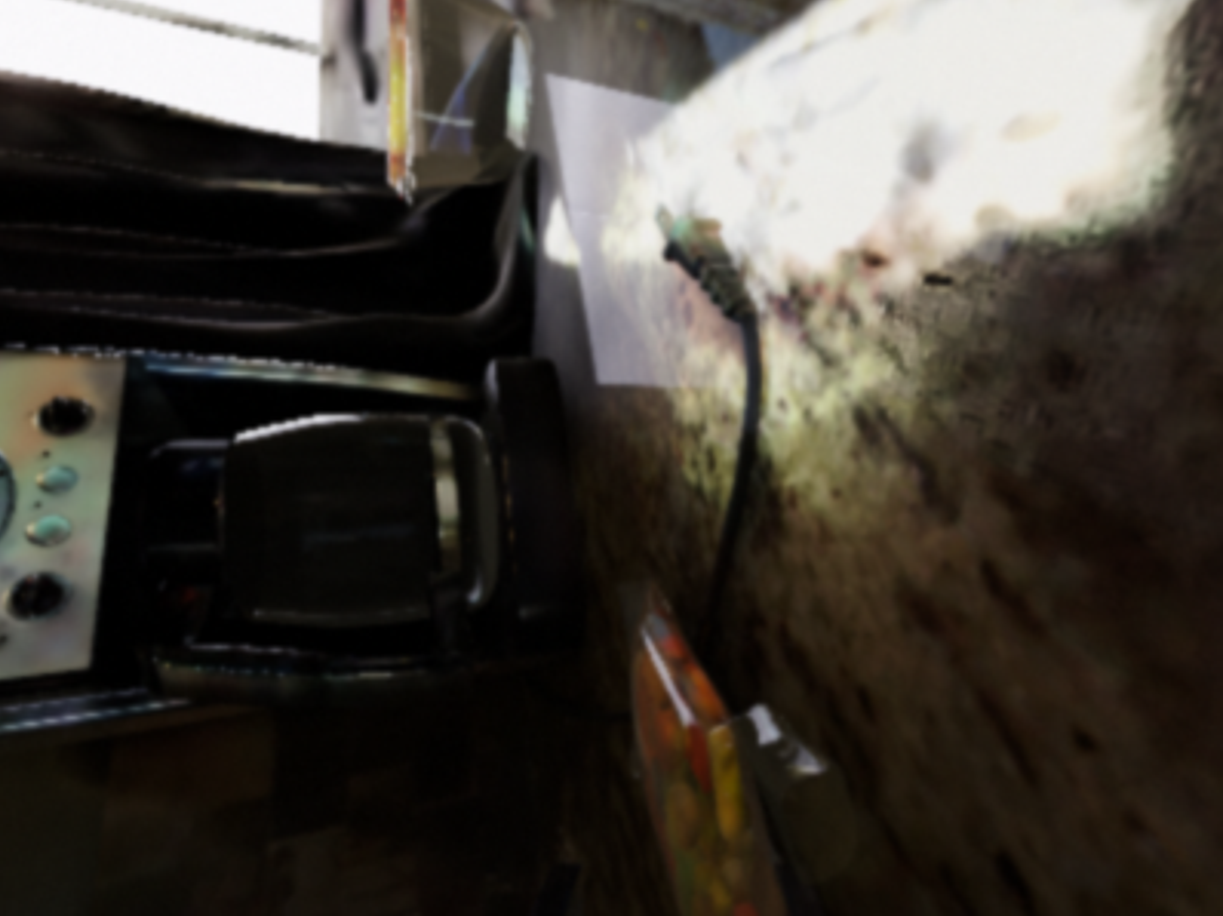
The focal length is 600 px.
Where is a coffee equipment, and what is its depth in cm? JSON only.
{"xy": [404, 548], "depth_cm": 33.7}
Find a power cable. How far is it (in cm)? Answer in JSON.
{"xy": [708, 262], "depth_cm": 18.3}
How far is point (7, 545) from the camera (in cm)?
26.7
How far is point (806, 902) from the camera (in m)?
0.119
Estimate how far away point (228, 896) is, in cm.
42.0
